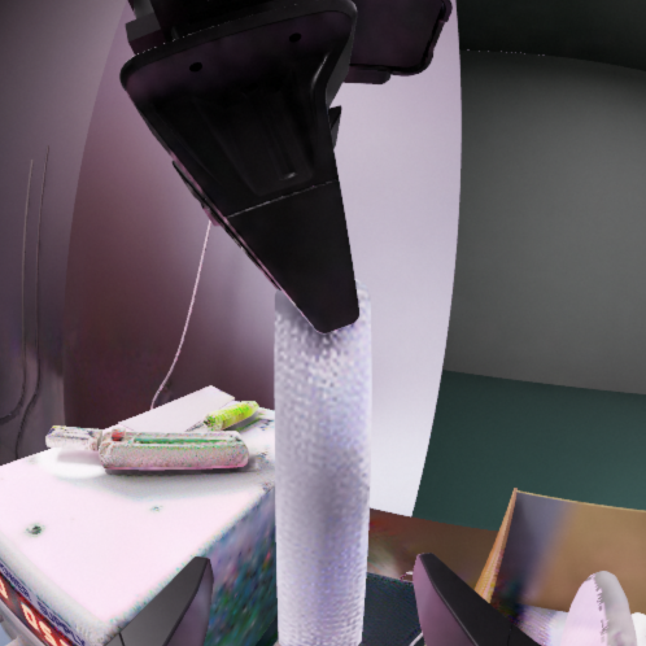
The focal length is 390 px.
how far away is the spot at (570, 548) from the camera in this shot approx. 9.2 inches
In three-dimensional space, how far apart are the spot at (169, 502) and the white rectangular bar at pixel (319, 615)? approx. 4.1 inches
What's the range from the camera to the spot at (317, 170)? approx. 3.4 inches
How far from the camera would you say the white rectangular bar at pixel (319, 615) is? approx. 3.6 inches
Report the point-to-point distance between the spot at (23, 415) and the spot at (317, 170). approx. 54.5 inches
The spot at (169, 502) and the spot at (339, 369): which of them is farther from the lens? the spot at (169, 502)
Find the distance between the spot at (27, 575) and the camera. approx. 3.7 inches
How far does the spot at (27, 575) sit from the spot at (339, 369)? approx. 5.4 inches
